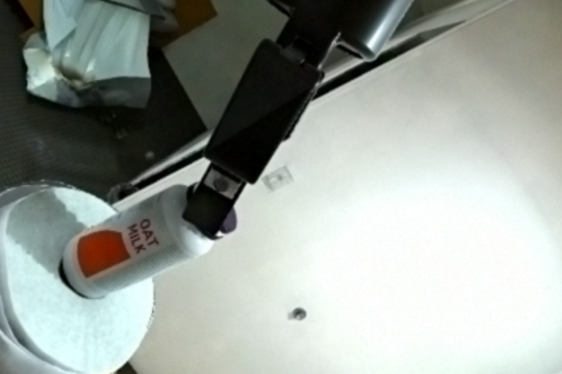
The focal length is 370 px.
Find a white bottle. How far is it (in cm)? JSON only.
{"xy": [159, 249], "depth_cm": 21.8}
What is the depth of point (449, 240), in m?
1.485
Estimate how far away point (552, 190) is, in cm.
140.8
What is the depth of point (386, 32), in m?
0.182
